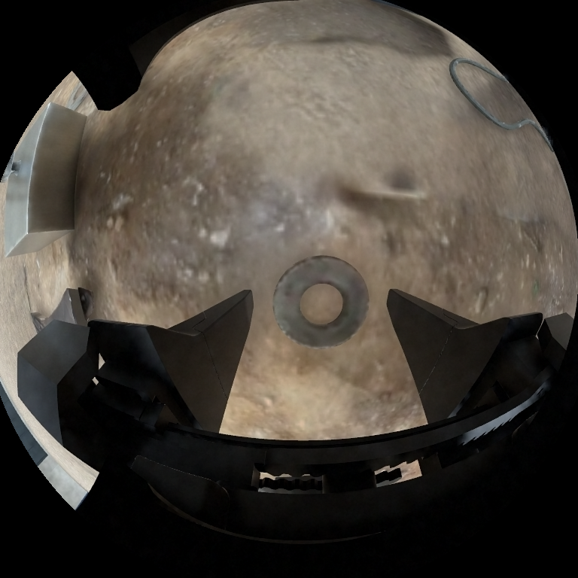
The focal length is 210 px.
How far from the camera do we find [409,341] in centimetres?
8.5

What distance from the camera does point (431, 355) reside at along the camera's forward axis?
0.07 m

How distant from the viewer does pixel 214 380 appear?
6.9 cm

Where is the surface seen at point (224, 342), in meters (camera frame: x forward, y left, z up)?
(0.077, 0.025, -0.021)

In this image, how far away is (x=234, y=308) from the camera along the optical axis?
0.09 m

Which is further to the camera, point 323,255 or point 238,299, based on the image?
point 323,255

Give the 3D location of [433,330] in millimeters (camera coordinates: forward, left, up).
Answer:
(68, -56, -16)

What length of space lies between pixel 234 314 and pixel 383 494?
8.0 cm

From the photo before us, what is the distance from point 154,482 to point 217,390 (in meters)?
0.06

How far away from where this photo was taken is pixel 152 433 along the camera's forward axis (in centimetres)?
3.8

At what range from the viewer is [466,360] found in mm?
49

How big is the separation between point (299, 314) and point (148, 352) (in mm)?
89

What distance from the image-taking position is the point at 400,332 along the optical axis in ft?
0.30

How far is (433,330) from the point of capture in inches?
2.69

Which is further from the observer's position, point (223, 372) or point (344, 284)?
point (344, 284)

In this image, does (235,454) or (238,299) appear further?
(238,299)

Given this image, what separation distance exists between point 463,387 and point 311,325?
0.287 ft
